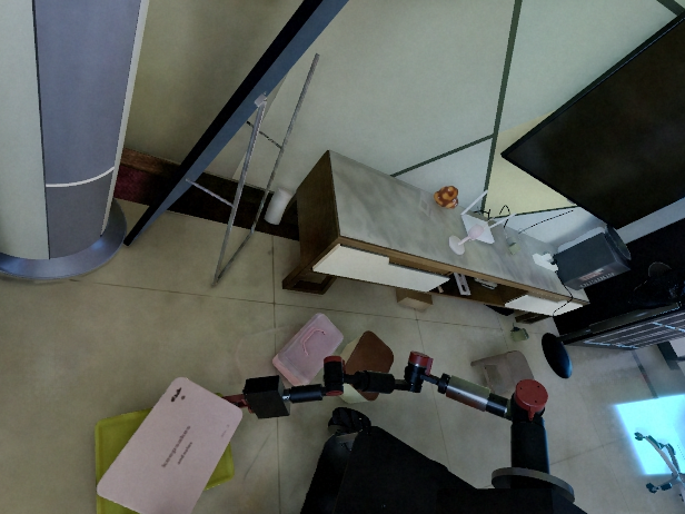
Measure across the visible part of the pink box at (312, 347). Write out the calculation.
Real size: about 26.1 cm
Edges: (285, 377), (334, 324)
Apparent size = sqrt((334 - 285)^2 + (377 - 324)^2) = 72 px
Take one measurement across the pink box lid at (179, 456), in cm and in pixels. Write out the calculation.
Real size: about 19.4 cm
Edges: (135, 432), (211, 473)
Apparent size = sqrt((211 - 135)^2 + (473 - 432)^2) = 86 px
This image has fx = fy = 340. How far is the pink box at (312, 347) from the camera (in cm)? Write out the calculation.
Distance = focal length * real size / apparent size = 340 * 26.1 / 72 = 123.2 cm
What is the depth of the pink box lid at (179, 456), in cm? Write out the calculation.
Distance = focal length * real size / apparent size = 340 * 19.4 / 86 = 76.7 cm
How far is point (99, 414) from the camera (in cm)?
90.7
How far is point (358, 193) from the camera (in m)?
1.288
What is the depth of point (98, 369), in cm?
94.7
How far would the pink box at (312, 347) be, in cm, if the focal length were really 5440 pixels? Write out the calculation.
Distance = focal length * real size / apparent size = 5440 * 26.1 / 72 = 1972.0 cm
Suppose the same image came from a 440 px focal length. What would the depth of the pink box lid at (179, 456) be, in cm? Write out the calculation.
Distance = focal length * real size / apparent size = 440 * 19.4 / 86 = 99.3 cm
